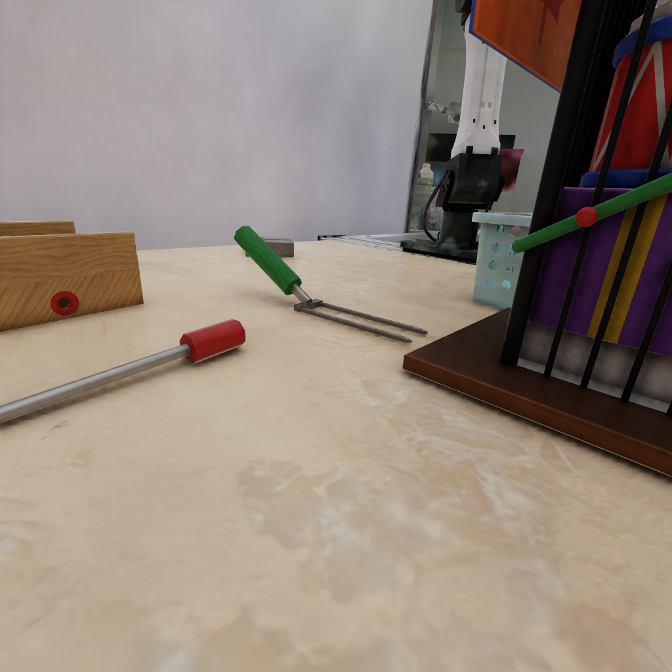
| nearer item, the narrow fork located at (245,235) vs the rod located at (200,346) | rod |
| the black barred tower located at (634,398) range from camera (inches) | 6.6 |
| measured depth of the light brown wooden block located at (59,268) (inches) | 9.7 |
| the spot at (572,73) distance to camera (inches) | 5.9 |
| viewer distance to the spot at (138,409) (inches) | 6.3 |
| farther of the spot at (20,117) and the spot at (362,415) | spot at (20,117) |
